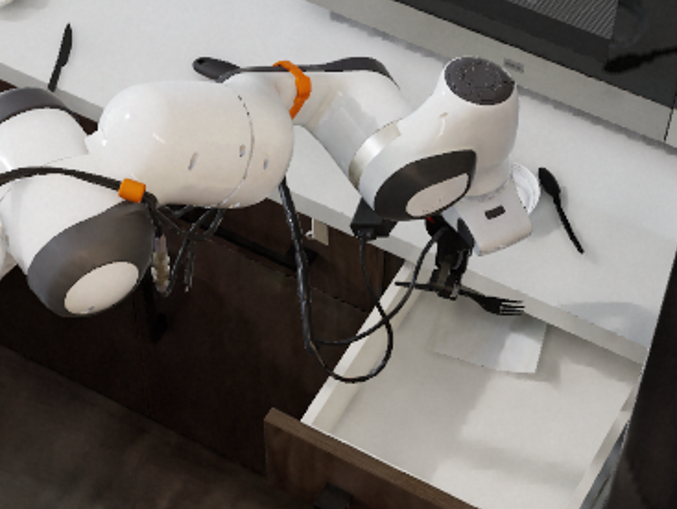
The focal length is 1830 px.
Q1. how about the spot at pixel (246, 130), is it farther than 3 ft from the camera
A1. yes

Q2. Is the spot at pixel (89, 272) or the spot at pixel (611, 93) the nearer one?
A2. the spot at pixel (89, 272)

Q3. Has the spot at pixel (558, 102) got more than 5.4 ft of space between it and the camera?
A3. yes

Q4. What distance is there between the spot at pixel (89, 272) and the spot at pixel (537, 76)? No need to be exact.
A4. 3 ft

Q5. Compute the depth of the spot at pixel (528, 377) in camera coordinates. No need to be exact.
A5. 7 ft

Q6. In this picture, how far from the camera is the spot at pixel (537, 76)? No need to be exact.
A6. 7 ft

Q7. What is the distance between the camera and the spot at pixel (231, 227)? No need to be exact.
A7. 8 ft

